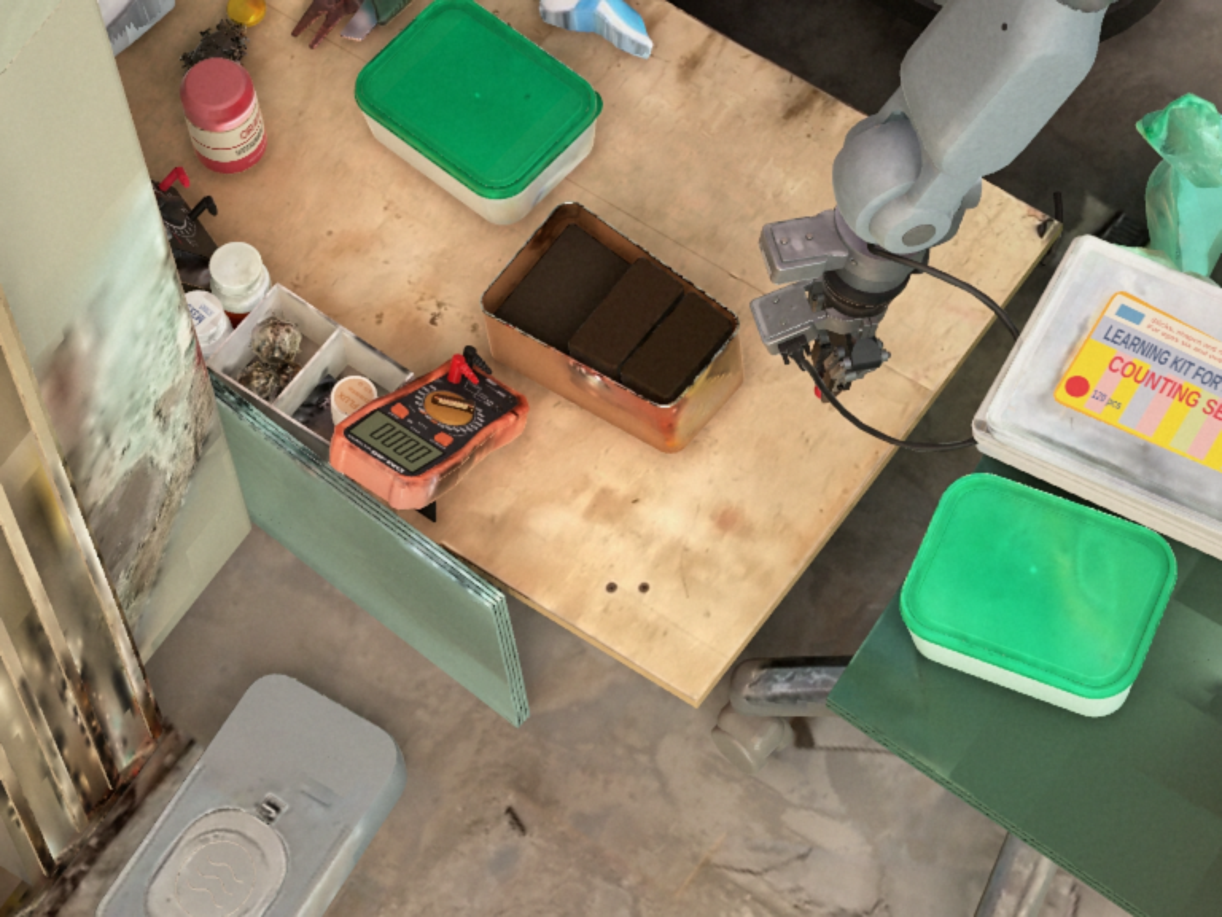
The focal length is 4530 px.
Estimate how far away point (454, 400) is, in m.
3.61
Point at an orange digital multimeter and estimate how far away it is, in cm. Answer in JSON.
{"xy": [384, 438], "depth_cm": 356.5}
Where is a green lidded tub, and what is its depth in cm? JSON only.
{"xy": [559, 167], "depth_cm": 376.1}
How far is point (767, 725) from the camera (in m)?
3.65
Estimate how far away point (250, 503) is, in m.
3.79
